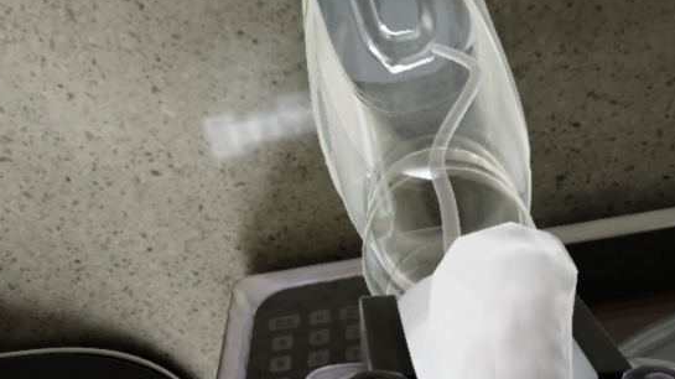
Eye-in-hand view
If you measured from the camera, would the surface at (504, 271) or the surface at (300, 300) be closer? The surface at (504, 271)
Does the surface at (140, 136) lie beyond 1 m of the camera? No
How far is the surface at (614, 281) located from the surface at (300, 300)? About 0.161 m
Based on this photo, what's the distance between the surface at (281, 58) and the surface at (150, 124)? About 0.083 m
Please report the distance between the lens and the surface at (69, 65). About 0.416 m
